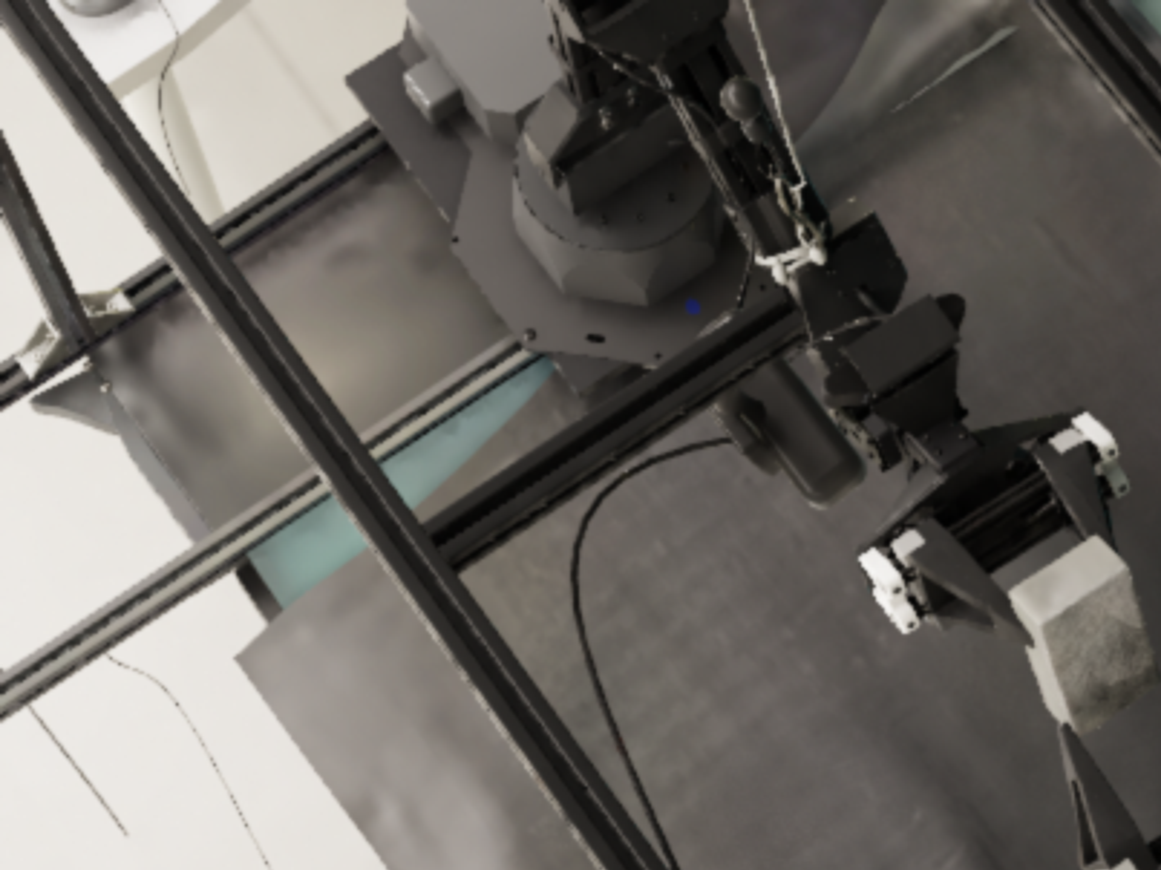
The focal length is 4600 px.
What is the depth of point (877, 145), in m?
2.879
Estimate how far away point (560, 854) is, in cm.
272.0
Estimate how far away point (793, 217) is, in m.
2.472
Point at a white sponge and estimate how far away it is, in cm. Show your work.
Position in the image: (1084, 594)
Opposite edges: (1029, 655), (1143, 617)
Apparent size = sqrt((1143 - 1029)^2 + (655 - 617)^2) = 120 px
Physical size ≈ 6.4 cm
Depth = focal length * physical size / apparent size = 4600 * 6.4 / 120 = 245.3 cm
